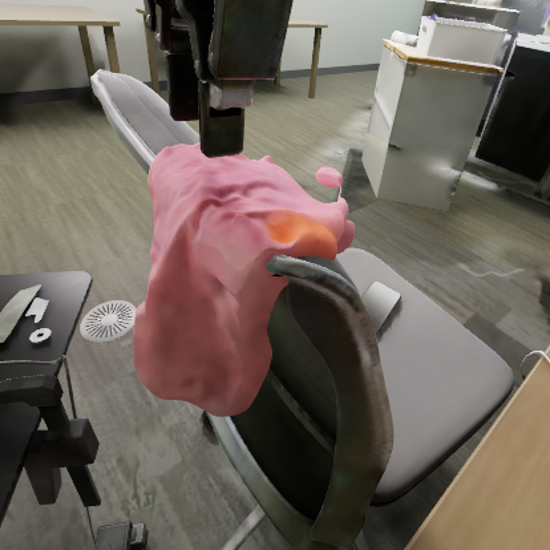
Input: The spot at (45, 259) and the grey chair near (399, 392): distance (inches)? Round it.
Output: 65 inches
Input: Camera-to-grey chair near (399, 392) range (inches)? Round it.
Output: 27 inches
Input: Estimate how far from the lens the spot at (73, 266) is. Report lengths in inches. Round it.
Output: 69 inches
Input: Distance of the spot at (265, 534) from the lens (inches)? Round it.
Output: 41 inches
